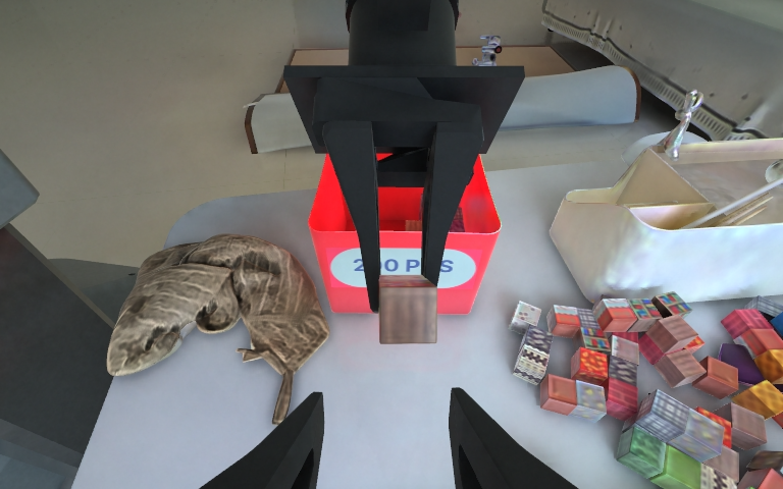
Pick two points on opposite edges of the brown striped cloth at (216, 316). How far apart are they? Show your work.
Physical size ≈ 17.5 cm
Edge pixels: (132, 290), (320, 348)
Apparent size = sqrt((320 - 132)^2 + (348 - 290)^2) = 197 px
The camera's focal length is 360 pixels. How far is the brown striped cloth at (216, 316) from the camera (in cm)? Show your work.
Distance = focal length * physical size / apparent size = 360 * 17.5 / 197 = 32.0 cm
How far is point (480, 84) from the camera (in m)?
0.154
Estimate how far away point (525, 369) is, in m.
0.280
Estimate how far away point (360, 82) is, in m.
0.151
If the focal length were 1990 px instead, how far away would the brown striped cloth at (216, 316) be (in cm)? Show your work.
Distance = focal length * physical size / apparent size = 1990 * 17.5 / 197 = 176.8 cm
